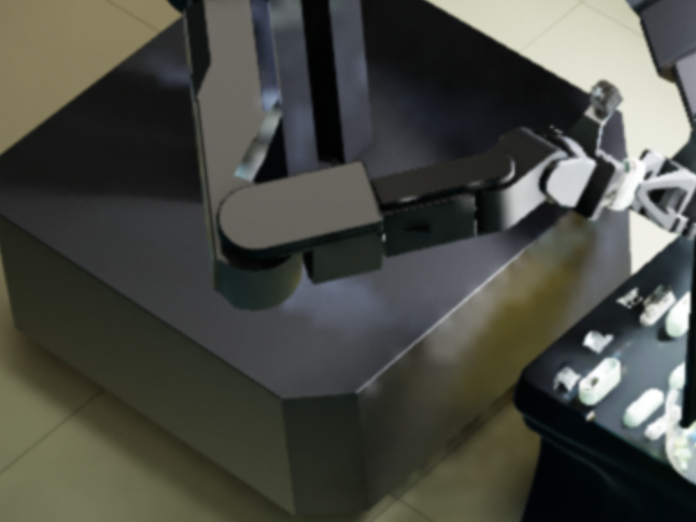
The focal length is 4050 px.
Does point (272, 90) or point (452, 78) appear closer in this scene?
point (272, 90)

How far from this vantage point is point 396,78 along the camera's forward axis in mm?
5004

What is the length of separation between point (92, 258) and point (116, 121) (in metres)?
0.23

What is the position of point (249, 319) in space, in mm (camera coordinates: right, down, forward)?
(-116, 68, 4739)

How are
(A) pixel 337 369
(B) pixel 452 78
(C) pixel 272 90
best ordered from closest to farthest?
(C) pixel 272 90 < (A) pixel 337 369 < (B) pixel 452 78

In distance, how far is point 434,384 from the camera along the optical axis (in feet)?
15.66

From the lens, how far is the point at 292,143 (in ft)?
15.73

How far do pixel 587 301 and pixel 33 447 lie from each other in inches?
27.56

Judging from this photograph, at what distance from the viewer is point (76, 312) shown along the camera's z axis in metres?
4.89

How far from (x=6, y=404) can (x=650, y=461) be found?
2.956ft

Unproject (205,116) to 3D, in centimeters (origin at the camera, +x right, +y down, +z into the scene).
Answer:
(-14.8, -15.1, 423.0)

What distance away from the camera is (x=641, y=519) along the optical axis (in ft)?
15.12

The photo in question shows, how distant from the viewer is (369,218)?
4.15m

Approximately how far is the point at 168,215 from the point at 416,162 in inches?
12.07

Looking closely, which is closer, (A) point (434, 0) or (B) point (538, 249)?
(B) point (538, 249)

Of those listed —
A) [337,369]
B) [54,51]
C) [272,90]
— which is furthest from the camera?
[54,51]

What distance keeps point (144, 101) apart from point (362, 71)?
0.32m

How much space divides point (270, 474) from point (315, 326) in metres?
0.19

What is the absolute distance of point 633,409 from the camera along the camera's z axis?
14.896ft

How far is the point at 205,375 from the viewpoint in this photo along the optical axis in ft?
15.58

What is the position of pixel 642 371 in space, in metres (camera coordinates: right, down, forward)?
(0.335, 0.126, 4.598)

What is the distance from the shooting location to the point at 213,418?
4.80 meters

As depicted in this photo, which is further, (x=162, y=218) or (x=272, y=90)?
(x=162, y=218)
